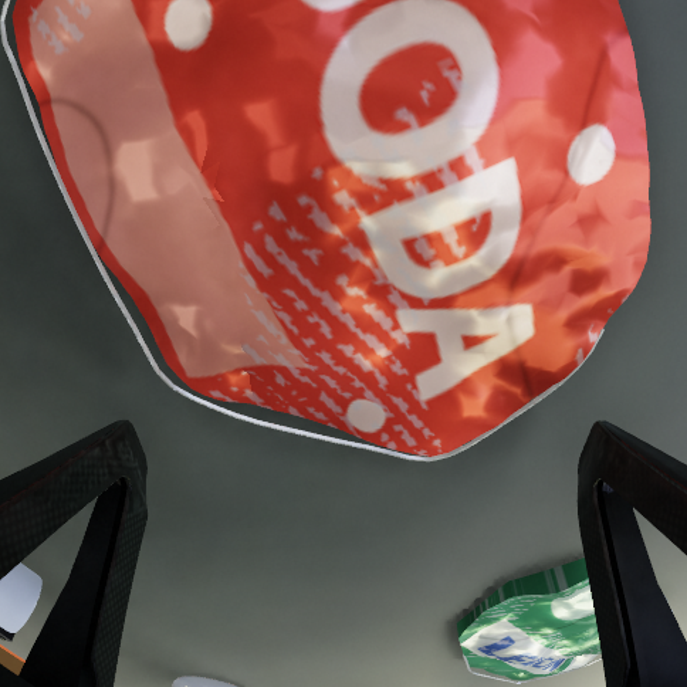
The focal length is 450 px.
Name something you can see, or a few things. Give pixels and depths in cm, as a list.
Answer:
- flattened green can (515, 636): 15.7 cm
- flattened red can (291, 124): 5.3 cm

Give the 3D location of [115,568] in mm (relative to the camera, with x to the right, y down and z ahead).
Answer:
(-45, 43, 72)

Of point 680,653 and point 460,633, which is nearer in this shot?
point 680,653

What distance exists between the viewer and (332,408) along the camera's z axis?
9.4 centimetres

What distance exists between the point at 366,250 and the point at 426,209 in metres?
0.011

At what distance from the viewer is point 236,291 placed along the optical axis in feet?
0.258

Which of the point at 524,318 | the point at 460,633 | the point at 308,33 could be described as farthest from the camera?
the point at 460,633

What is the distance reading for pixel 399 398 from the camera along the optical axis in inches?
3.47

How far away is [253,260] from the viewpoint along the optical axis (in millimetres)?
69

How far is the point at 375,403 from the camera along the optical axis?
0.299 ft

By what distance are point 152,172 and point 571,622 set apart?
0.207 metres

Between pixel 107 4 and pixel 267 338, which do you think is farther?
pixel 267 338

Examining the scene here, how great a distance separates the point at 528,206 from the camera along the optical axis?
0.062 meters

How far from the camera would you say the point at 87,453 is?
0.228 ft

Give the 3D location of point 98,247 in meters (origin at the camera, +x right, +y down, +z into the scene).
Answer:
(-0.046, -0.018, 0.074)

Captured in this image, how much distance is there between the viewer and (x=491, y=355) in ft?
0.261

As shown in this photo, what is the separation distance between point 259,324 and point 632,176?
71 millimetres

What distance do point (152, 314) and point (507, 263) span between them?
6.7cm
